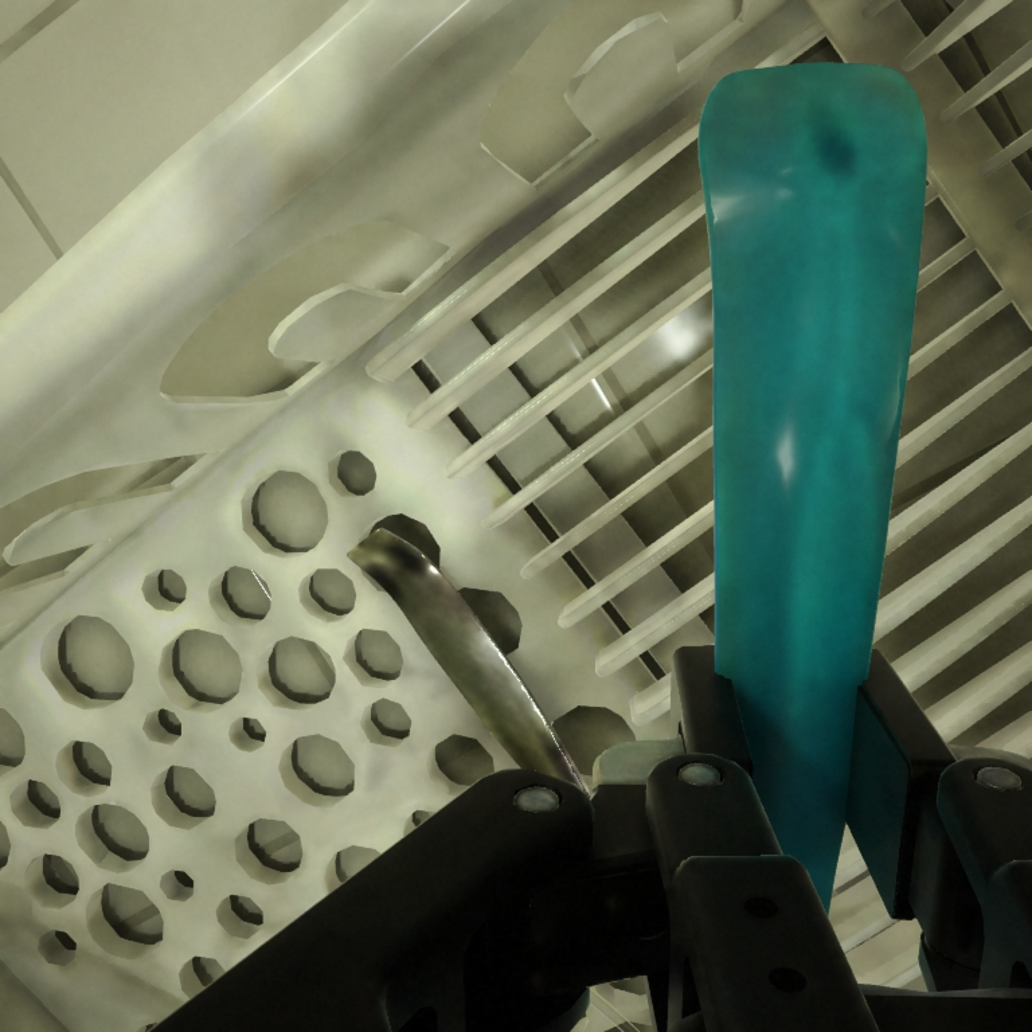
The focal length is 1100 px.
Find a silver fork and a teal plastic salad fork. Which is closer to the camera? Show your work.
Silver fork: pixel (434, 605), depth ≈ 28.4 cm
Teal plastic salad fork: pixel (789, 218), depth ≈ 14.1 cm
Comparison: 14.1 < 28.4
Closer to the camera: teal plastic salad fork
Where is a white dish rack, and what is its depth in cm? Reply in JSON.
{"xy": [249, 183], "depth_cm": 17.3}
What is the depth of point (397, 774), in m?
0.303
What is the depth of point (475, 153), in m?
0.205
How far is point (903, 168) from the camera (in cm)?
14.2
